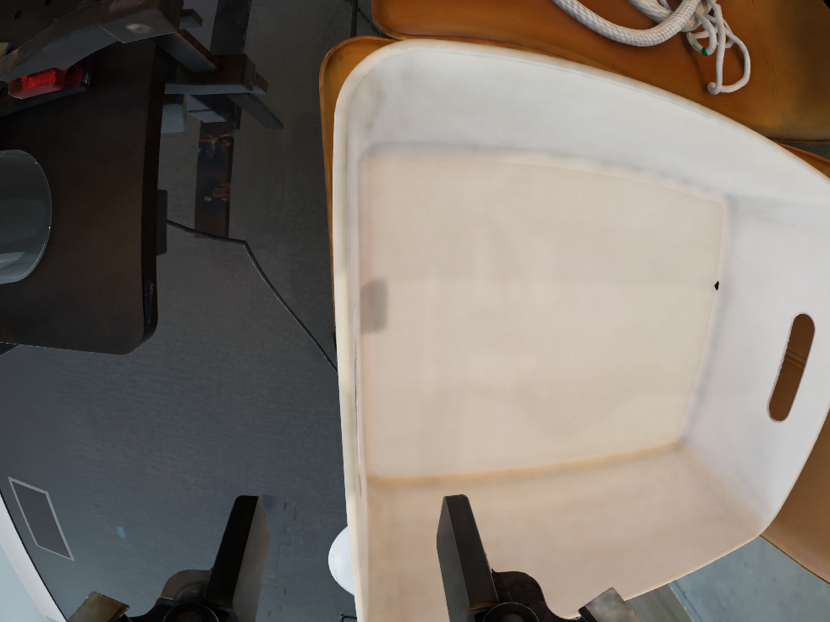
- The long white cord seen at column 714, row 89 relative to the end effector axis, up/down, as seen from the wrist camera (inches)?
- 8.6 inches up.
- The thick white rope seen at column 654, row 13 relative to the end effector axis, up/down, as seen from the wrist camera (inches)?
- 10.9 inches up.
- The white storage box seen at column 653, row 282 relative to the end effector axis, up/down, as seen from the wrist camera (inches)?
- 1.3 inches up.
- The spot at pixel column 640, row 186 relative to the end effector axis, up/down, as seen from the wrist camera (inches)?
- 4.3 inches up.
